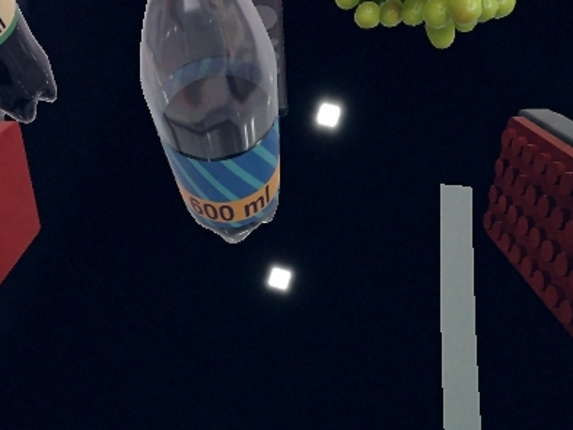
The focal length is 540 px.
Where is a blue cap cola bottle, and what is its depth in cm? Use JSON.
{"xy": [226, 107], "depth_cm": 22.9}
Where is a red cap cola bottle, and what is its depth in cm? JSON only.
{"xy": [12, 59], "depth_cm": 37.0}
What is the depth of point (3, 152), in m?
0.09
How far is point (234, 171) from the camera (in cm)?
27.3
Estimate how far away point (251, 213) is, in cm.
32.4
